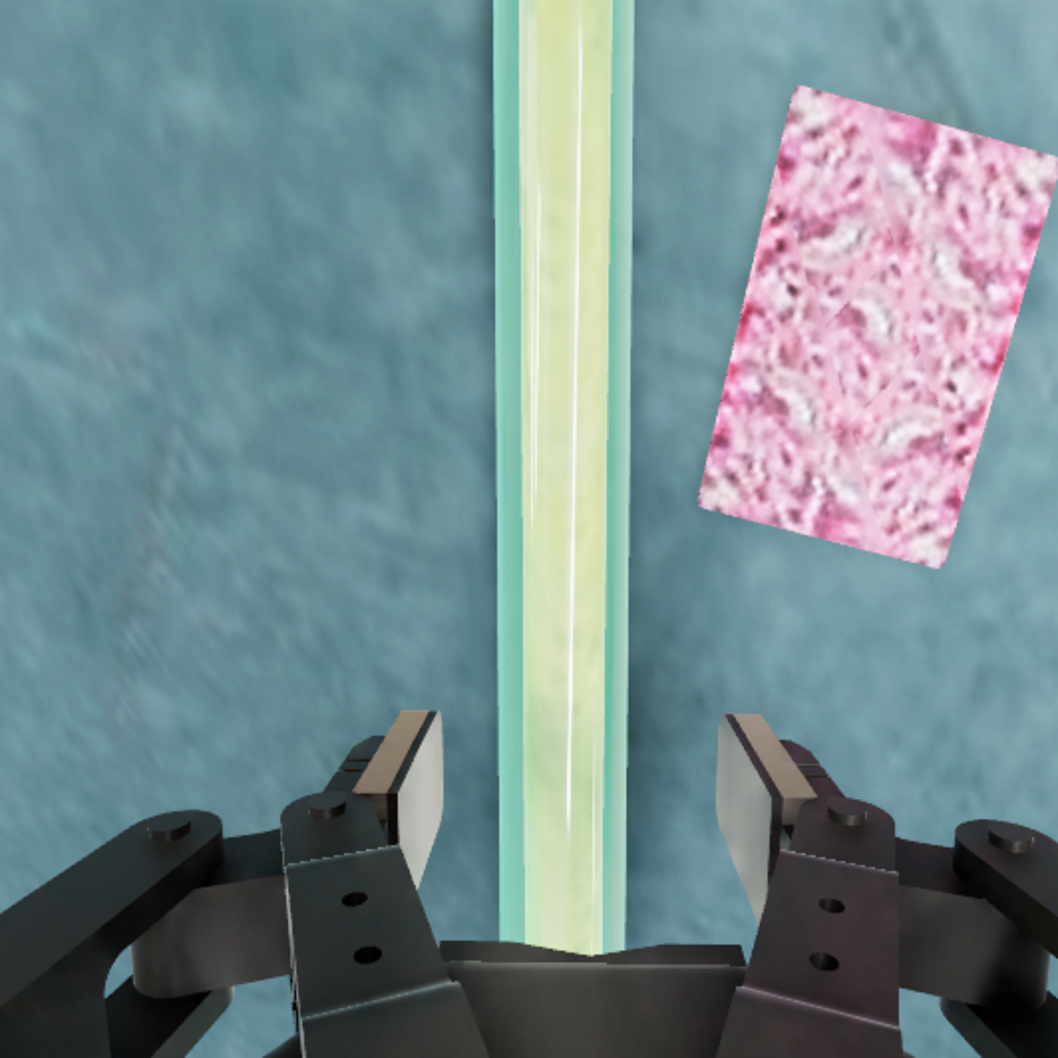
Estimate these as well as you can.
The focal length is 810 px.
The range from the camera to the pink patterned card is 172 mm.
The width of the pink patterned card is 57 mm.
Based on the photo, the length of the pink patterned card is estimated at 87 mm.
